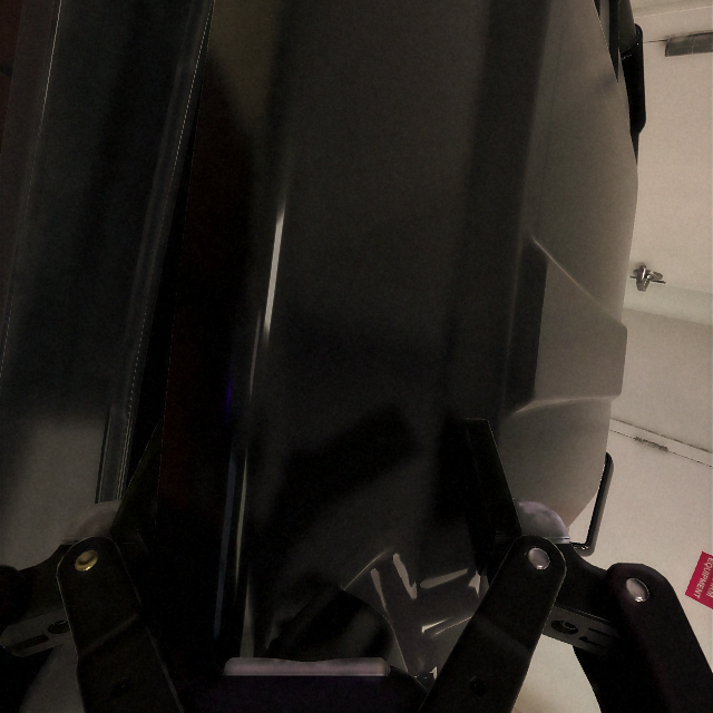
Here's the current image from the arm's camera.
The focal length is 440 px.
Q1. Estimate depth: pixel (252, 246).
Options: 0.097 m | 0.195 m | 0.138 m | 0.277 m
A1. 0.097 m

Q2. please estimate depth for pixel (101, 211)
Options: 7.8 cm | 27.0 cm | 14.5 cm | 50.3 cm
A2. 14.5 cm

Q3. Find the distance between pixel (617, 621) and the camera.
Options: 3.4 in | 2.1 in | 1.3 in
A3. 3.4 in

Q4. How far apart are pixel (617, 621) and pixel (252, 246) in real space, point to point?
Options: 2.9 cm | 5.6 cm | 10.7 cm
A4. 10.7 cm

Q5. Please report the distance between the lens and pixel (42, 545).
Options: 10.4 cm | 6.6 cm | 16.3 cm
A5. 16.3 cm

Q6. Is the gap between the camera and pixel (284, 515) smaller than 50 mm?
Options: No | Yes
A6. No

